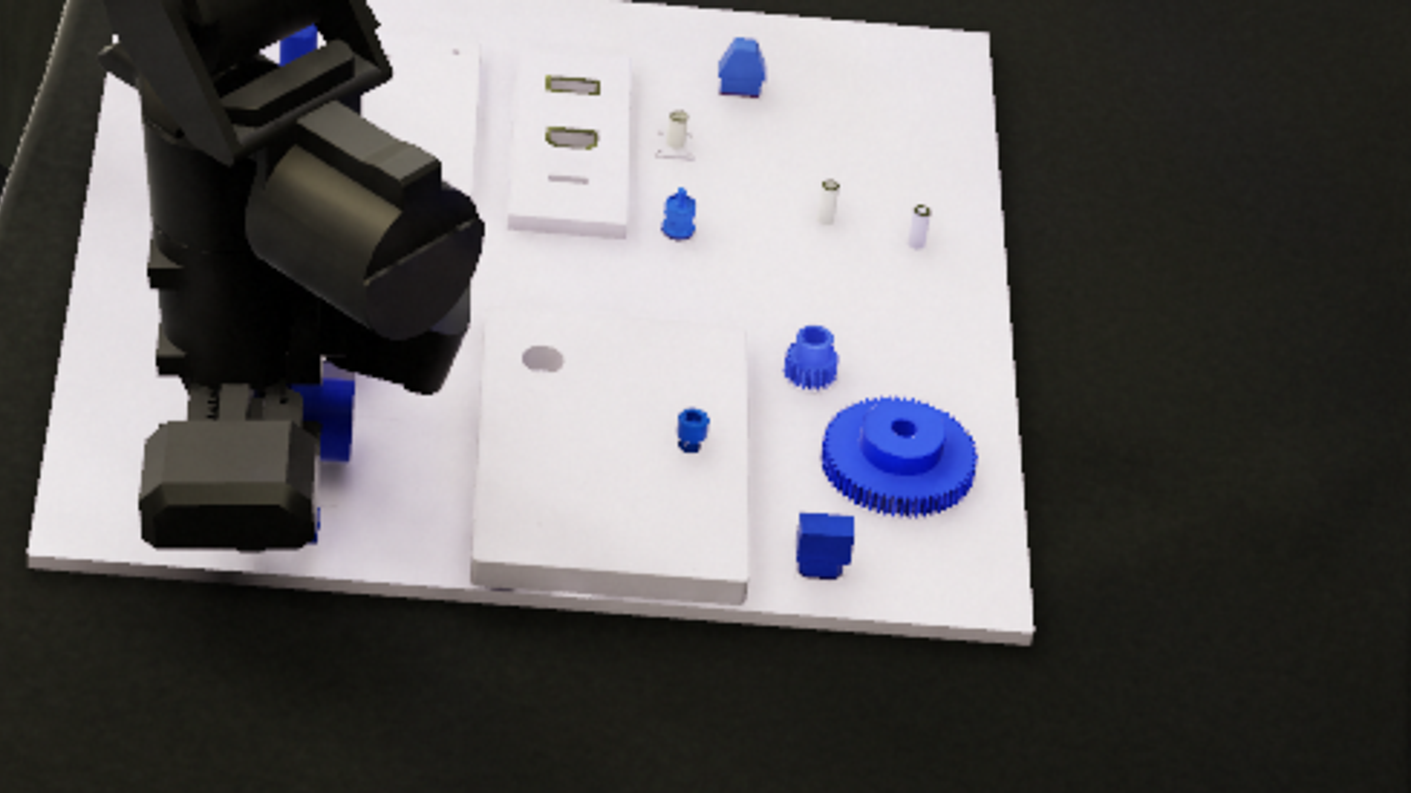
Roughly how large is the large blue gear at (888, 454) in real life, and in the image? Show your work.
True span ≈ 6.1 cm
Endpoints: (822, 441), (974, 471)
Apparent span = √((974 - 822)² + (471 - 441)²) = 155 px
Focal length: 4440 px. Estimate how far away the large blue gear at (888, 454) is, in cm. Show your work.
Distance = focal length · true span / apparent span = 4440 · 6.1 / 155 = 174.7 cm
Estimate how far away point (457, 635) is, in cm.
168.1
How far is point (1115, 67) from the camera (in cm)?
199.5
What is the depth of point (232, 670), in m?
1.654
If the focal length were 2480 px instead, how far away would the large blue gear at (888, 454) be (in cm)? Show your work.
Distance = focal length · true span / apparent span = 2480 · 6.1 / 155 = 97.6 cm
